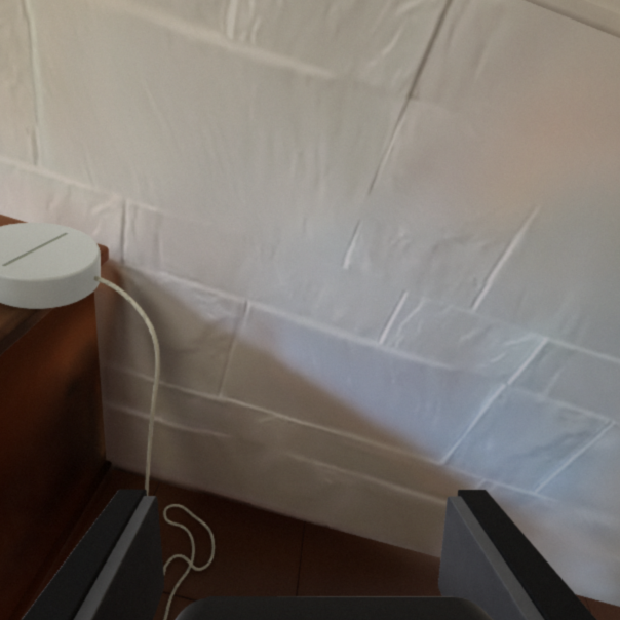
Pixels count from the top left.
What's the depth to the point at 82,604 (centimeters)? A rough figure will do. Answer: approx. 6 centimetres
Work out how far the point at 63,612 is from the camera's viewpoint. Report lengths in centimeters. A rough figure will do. Answer: approx. 6 centimetres
Going by depth from the camera, is the point at 56,292 the nearer one relative to the point at 454,521? (yes/no) Answer: no
Let me know whether the point at 101,565 is farther from the camera than 9.2 centimetres. (yes/no) Answer: no
camera to the point at 18,307 distance pls
Report lengths in centimeters. A rough figure will do. Answer: approx. 34 centimetres
